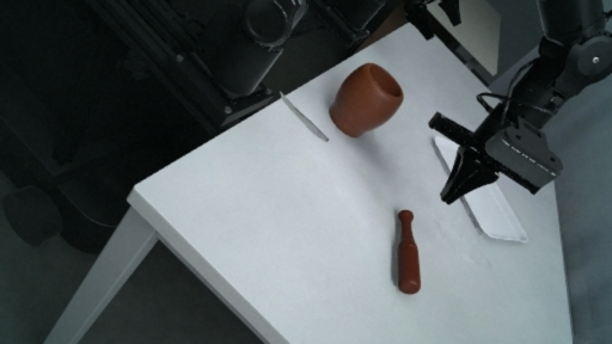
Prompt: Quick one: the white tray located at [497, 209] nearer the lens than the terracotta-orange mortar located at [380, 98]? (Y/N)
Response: N

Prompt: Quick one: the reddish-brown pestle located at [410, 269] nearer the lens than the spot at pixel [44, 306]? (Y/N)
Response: Y

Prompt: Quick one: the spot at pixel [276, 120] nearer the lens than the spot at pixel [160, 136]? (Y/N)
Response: Y

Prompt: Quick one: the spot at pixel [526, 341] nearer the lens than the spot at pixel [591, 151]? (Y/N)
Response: Y

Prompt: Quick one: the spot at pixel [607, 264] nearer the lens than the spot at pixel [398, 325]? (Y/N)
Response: N

